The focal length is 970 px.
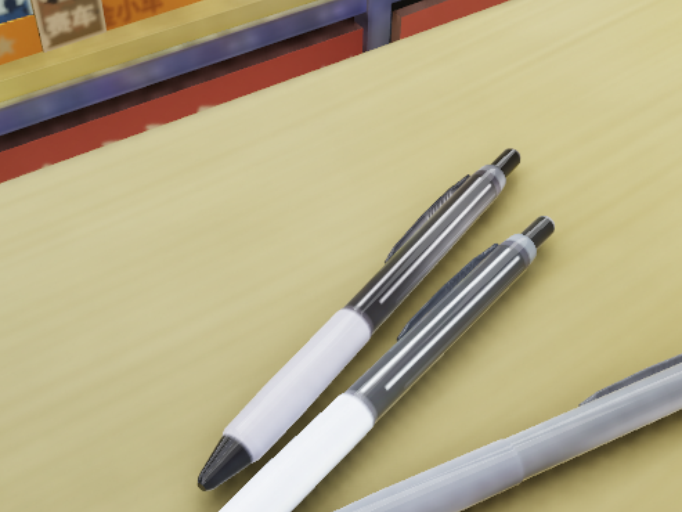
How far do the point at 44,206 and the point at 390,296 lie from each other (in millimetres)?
107

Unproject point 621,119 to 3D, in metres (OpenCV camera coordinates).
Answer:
(0.093, -0.045, 0.320)

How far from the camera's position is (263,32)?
3.692ft

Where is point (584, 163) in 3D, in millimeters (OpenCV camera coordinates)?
(76, -29, 302)

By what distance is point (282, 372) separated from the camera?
22.5 cm

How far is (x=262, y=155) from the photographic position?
0.302 m

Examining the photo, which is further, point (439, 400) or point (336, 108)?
point (336, 108)

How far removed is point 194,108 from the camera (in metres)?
1.138

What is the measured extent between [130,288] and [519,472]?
0.373 feet

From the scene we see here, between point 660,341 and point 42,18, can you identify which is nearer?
point 660,341

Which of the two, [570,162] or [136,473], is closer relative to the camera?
[136,473]

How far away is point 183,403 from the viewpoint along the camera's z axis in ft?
0.759

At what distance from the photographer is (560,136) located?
0.312 m

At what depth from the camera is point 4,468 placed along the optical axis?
0.714ft

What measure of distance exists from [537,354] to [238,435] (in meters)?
0.080

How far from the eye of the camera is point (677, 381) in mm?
224

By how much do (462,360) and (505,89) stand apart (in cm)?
12.5
